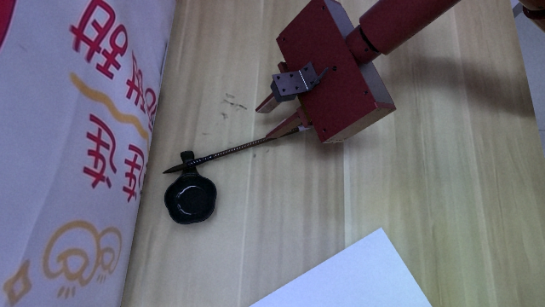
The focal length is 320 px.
**what is distance between the surface at [2, 226] and the black ink pot seen at [186, 201]
[centimeters]**
25.0 cm

**So is the sumi brush seen at [170, 170] further from the camera than 60 cm, would you say? Write 1 for yes and 0 for no.**
0

**If you measured straight from the sumi brush seen at [170, 170] to the surface at [389, 141] with a ruler, what would you get, in centimeters?**
32.4 cm

**The surface at [65, 3] to the surface at [288, 76], how far, in centimeters?**
20.8 cm

**Estimate the real-world distance between the surface at [249, 189] and the surface at [381, 231]. [centimeters]**
19.1 cm

**Let me know the depth of the surface at [65, 3]. [centimeters]**
25.7 cm

